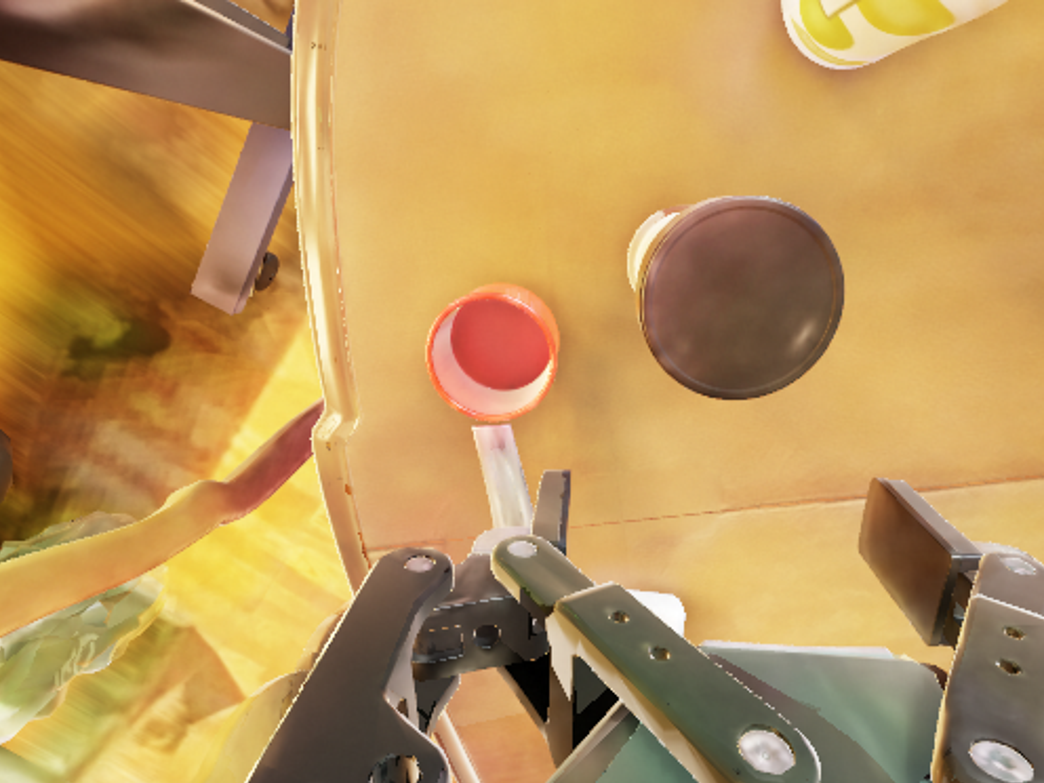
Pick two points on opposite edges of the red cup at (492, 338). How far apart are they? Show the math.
Real size ≈ 5.4 cm
Endpoints: (492, 284), (492, 420)
Apparent size = 420 - 284 = 136 px
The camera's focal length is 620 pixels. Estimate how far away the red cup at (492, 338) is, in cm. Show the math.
Distance = focal length · real size / apparent size = 620 · 5.4 / 136 = 24.6 cm
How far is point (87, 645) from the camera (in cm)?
87.0
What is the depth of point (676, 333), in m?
0.15
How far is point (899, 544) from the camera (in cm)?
14.0
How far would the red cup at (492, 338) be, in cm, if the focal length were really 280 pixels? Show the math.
Distance = focal length · real size / apparent size = 280 · 5.4 / 136 = 11.1 cm
